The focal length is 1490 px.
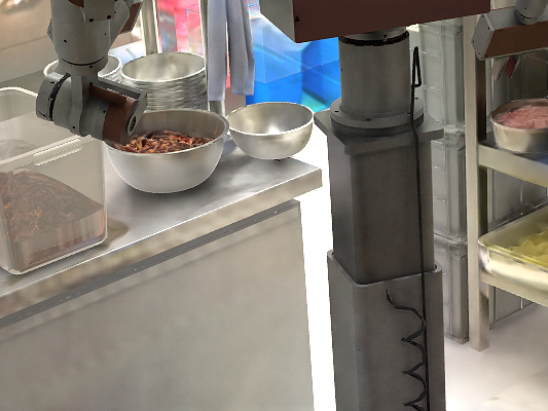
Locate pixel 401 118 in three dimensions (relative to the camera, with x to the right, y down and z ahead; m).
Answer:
(0.179, -0.122, 2.102)

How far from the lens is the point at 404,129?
2.11 meters

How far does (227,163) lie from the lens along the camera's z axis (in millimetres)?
2783

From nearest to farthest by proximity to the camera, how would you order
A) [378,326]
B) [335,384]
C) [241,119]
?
[378,326] < [335,384] < [241,119]

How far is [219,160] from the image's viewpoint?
9.188 feet

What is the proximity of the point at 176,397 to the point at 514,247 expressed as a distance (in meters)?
1.24

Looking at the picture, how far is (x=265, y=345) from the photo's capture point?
2792mm

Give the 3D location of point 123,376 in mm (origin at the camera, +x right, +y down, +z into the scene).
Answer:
(-260, 296, 2582)

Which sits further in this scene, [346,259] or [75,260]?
[75,260]

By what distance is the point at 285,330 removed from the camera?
2.82m

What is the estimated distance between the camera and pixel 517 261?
11.492 ft

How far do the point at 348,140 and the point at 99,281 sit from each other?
1.981ft

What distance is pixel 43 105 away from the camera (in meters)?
2.25

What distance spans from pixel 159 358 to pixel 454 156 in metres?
1.21

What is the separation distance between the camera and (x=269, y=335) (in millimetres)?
2792

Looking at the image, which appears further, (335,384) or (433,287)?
(335,384)

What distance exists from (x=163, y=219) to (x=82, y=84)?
43.1 centimetres
